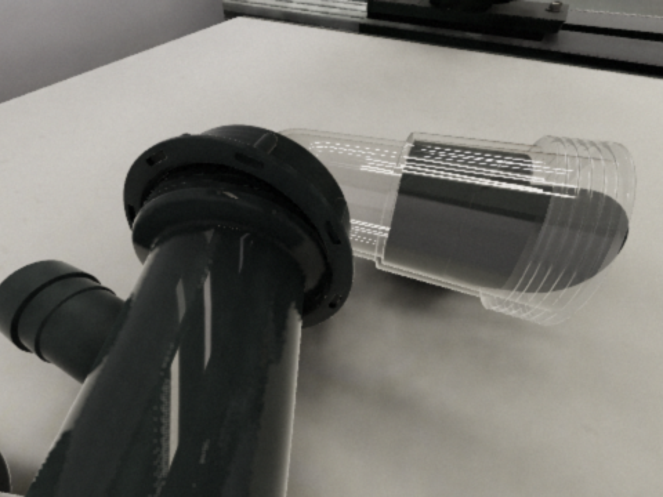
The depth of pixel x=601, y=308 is 5 in.
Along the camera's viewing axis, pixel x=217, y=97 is 9 in out.
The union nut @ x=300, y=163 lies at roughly 3 in from the camera.
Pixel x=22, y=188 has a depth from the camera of 6 in.
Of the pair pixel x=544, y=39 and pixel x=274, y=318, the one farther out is pixel x=544, y=39.
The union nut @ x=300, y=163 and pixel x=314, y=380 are 3 in apart.
